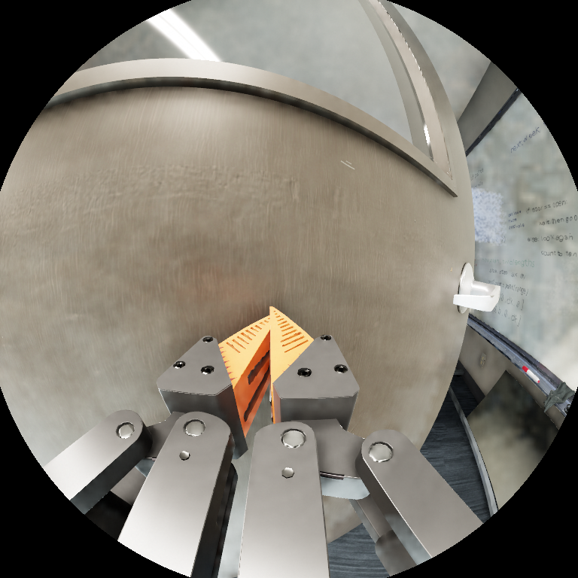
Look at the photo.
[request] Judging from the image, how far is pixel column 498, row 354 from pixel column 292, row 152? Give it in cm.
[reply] approx. 180.8 cm
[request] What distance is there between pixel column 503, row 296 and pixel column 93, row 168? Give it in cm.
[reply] approx. 141.4 cm
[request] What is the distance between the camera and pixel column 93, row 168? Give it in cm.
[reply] approx. 5.7 cm
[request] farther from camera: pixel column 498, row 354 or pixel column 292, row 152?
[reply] pixel column 498, row 354
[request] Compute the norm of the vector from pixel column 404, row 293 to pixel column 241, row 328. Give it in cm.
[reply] approx. 14.8 cm
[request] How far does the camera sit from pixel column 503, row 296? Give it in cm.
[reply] approx. 71.1 cm
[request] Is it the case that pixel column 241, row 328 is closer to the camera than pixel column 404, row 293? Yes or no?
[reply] yes
